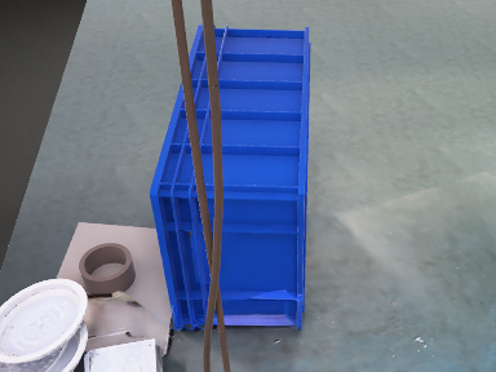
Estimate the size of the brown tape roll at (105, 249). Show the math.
Real size ~ 10.5 cm
Edge pixels: (100, 244), (113, 296)
Size in the image = sqrt((113 - 100)**2 + (296 - 244)**2) = 54 px
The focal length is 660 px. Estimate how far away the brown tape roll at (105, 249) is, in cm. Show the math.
Distance from the camera = focal length * real size / size in the image = 660 * 10.5 / 54 = 128.3 cm
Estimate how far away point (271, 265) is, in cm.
106.9
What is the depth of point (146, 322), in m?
1.158
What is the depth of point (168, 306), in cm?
118.4
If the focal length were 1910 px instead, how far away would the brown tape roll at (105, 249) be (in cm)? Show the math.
Distance from the camera = focal length * real size / size in the image = 1910 * 10.5 / 54 = 371.4 cm
